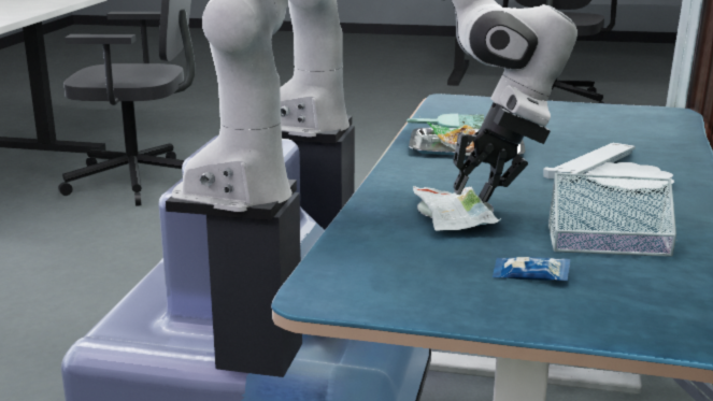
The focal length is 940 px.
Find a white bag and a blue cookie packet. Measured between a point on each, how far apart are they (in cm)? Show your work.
White bag: at (474, 211), depth ~ 165.3 cm
Blue cookie packet: at (524, 270), depth ~ 143.4 cm
Gap across the image ~ 10.7 cm
Depth gap = 165.3 - 143.4 = 21.9 cm
Total distance = sqrt(gap across the image**2 + depth gap**2) = sqrt(10.7**2 + 21.9**2) = 24.4 cm
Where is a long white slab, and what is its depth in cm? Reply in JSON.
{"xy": [578, 168], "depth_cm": 188.9}
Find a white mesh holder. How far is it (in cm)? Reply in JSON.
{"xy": [555, 194], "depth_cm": 157.4}
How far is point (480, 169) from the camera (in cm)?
194.0
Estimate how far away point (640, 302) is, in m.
1.359
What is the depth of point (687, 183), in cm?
184.2
